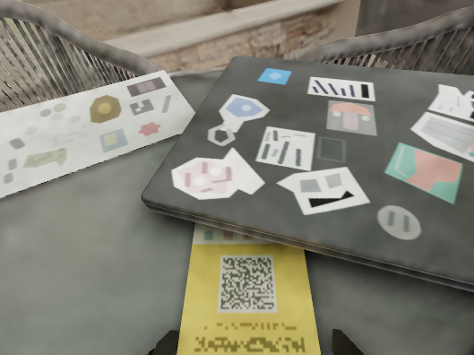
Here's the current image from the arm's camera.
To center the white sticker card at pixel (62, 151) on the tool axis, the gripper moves 7.5 in to the left and 3.3 in up.
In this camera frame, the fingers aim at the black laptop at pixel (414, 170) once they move up.
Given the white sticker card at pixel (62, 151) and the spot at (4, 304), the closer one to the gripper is the spot at (4, 304).
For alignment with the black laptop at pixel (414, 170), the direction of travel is right.
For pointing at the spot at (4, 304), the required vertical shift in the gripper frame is down.
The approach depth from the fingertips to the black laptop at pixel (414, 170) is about 2.8 in.
